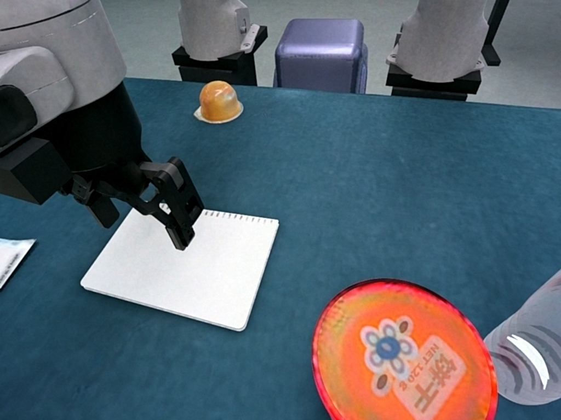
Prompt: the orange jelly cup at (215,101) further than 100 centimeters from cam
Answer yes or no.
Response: no

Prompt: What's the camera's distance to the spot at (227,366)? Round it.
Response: 32 centimeters or so.

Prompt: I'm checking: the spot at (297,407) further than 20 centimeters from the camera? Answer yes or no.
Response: yes

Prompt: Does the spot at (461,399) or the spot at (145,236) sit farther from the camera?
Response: I think the spot at (145,236).

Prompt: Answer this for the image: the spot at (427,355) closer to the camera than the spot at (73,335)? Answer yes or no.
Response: yes

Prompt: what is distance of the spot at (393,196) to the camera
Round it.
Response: Looks like 46 centimeters.

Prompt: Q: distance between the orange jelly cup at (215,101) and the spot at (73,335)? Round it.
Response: About 42 centimeters apart.

